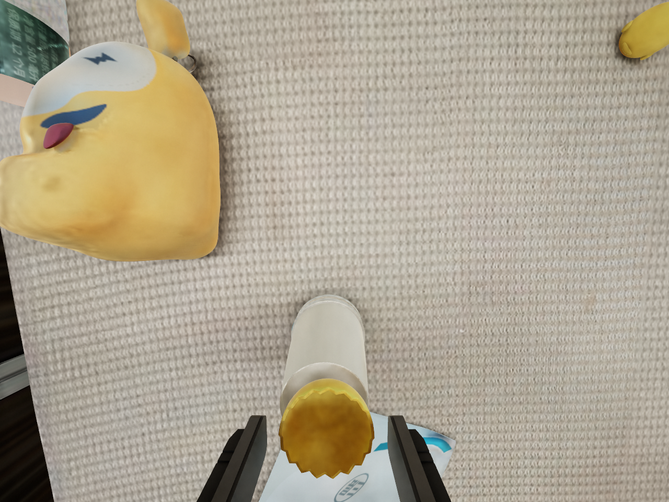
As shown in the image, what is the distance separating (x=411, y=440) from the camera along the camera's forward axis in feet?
0.309

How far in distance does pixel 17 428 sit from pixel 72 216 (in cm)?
43.3

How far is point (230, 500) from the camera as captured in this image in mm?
73

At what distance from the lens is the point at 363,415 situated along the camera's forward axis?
11.9cm

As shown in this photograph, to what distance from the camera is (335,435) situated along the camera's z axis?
12.5cm

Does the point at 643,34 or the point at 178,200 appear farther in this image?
the point at 643,34

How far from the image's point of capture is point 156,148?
137 millimetres

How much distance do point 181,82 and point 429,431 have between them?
39.9cm

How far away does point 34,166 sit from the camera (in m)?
0.113

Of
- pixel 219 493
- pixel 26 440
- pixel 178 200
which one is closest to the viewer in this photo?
pixel 219 493

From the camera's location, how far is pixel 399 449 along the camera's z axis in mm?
92

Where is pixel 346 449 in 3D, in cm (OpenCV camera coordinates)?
(0.6, 10.9, 11.9)

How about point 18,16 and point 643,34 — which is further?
point 643,34

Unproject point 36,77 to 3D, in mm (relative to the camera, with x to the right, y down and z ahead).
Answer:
(-235, -137, 171)

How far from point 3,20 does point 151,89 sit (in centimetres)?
14.2

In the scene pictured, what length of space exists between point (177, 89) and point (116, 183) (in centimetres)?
7.7

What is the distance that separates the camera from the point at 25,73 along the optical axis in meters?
0.166

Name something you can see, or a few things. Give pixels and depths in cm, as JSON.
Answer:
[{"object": "small yellow toy chick", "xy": [634, 37], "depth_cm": 19.5}, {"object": "yellow plush toy", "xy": [138, 126], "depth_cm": 13.0}]
